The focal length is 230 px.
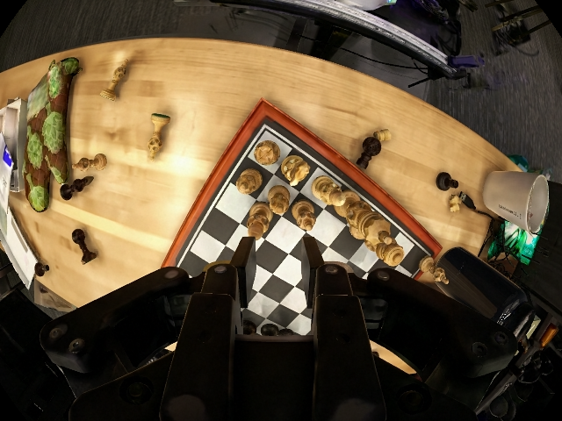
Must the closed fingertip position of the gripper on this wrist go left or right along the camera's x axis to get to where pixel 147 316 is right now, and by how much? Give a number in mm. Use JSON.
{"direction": "left", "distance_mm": 49}

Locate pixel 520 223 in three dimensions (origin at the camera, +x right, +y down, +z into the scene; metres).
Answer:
(0.383, 0.020, 0.218)

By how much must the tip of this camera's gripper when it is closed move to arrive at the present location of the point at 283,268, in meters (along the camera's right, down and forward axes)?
(0.005, 0.060, 0.191)

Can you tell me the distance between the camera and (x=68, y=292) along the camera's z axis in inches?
14.32

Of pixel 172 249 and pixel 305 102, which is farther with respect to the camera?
pixel 172 249

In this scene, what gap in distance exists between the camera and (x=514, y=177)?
0.752 ft

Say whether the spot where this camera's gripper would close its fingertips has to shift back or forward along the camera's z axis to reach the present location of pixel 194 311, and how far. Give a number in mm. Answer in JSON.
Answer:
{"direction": "back", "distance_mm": 77}

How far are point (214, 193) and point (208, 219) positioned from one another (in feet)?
0.124

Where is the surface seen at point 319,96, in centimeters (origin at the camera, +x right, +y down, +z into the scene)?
(5.1, -15.2, 27.4)

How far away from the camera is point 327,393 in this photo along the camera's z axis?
0.092ft

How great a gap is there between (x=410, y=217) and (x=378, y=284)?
0.935ft

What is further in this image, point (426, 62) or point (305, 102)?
point (426, 62)

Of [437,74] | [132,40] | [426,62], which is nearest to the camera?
[132,40]

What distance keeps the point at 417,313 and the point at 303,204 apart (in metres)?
0.221

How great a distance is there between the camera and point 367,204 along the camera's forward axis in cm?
23.3

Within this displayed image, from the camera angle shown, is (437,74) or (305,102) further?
(437,74)

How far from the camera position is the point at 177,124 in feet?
0.920

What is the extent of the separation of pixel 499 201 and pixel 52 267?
37.70 inches

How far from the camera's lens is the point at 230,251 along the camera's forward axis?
30.9cm

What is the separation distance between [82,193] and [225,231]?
0.952ft

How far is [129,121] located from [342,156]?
319 millimetres

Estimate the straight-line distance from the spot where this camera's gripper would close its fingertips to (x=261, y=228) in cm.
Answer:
10.0

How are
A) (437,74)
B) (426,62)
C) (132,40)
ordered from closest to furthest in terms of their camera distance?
(132,40)
(426,62)
(437,74)

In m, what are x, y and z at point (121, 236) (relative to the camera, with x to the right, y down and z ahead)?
(-0.275, 0.045, 0.323)

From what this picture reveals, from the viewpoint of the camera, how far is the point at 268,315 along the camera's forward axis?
34.0 cm

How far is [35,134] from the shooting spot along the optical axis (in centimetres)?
23.9

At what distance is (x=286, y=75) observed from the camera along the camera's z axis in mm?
266
